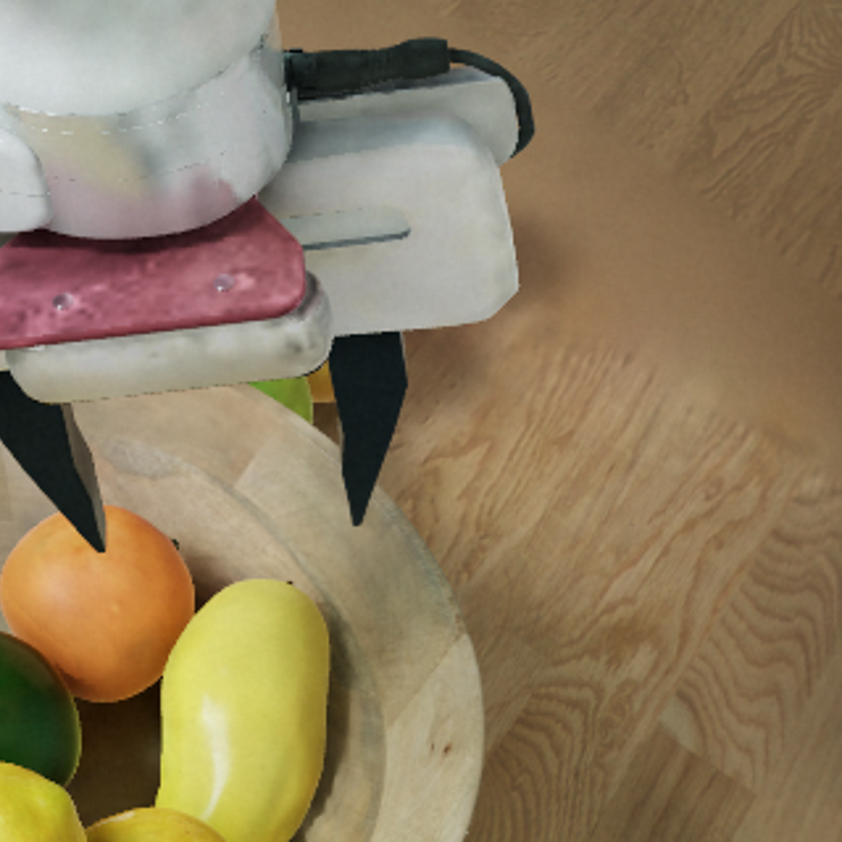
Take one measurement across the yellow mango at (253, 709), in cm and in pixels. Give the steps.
Physical span ≈ 6.3 cm
Endpoints: (161, 706), (326, 713)
Span in the image = √((326 − 161)² + (713 − 706)²) = 165 px
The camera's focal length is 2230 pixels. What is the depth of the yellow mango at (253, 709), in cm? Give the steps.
Distance = focal length × physical span / span in the image = 2230 × 6.3 / 165 = 85.1 cm
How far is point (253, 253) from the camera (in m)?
0.593
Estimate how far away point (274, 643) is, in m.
0.841
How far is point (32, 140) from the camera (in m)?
0.574
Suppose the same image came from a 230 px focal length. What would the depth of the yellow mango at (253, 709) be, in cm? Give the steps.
Distance = focal length × physical span / span in the image = 230 × 6.3 / 165 = 8.8 cm
